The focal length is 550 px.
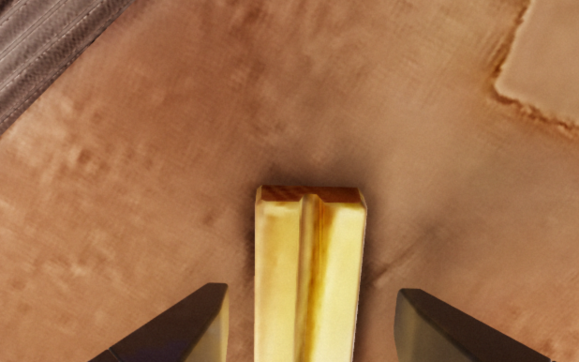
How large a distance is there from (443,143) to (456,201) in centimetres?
1.2

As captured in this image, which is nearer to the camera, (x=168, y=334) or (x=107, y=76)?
(x=168, y=334)

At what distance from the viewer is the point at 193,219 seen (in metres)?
0.109

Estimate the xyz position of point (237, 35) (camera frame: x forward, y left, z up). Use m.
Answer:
(0.097, 0.009, 0.025)

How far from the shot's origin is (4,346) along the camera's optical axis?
122 mm

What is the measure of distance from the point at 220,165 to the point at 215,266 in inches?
0.88

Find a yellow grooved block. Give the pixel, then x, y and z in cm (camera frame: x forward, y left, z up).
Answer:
[314,235], at (10.6, -0.5, -1.1)

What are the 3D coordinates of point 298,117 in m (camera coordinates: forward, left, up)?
(0.101, -0.002, 0.012)

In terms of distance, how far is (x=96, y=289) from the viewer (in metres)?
0.115

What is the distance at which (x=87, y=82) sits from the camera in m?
0.100

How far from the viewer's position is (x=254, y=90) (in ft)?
0.327

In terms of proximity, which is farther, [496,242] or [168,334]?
[496,242]

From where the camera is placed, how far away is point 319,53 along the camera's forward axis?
98 millimetres

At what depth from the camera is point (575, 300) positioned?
0.118 meters

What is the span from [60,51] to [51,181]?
0.031 meters

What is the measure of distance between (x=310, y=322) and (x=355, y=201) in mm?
30

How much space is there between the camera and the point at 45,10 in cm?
11.5
